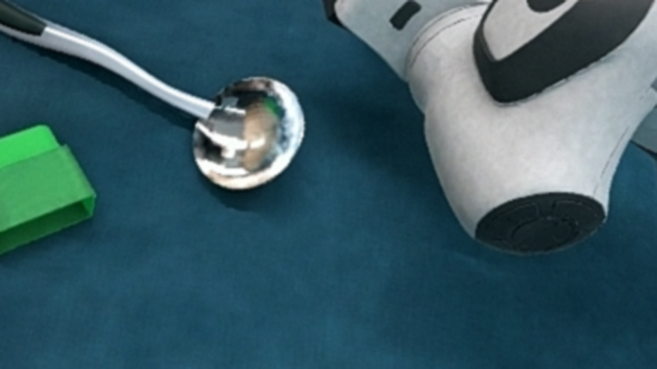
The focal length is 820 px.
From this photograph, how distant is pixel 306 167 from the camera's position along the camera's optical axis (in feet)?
1.885

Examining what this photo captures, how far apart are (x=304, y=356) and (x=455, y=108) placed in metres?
0.181

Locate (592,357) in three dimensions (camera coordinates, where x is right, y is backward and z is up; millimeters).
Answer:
(187, -568, -123)

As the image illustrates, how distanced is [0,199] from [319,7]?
0.966 ft

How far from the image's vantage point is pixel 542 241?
43.4cm

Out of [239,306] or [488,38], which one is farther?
[239,306]

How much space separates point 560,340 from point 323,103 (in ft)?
0.791

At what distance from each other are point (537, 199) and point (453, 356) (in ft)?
0.568

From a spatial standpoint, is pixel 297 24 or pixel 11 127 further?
pixel 297 24

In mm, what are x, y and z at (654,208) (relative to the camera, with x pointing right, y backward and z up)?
(269, -656, -20)

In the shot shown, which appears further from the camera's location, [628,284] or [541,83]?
[628,284]

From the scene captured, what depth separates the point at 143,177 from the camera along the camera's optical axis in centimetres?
53.4

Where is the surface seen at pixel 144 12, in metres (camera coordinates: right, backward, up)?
(-0.132, -0.598, 0.124)

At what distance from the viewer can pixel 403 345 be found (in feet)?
1.740

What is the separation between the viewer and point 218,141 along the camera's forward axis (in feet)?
1.837

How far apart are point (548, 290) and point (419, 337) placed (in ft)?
0.370

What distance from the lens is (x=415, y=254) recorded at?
56.6 centimetres

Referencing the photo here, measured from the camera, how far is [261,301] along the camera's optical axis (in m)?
0.517

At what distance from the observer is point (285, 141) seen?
0.549m

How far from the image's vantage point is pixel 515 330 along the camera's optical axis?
56.1 cm

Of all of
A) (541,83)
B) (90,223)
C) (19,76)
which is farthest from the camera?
(19,76)

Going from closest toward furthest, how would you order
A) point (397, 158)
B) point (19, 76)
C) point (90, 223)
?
point (90, 223) < point (19, 76) < point (397, 158)

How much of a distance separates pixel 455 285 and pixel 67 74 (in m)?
0.298
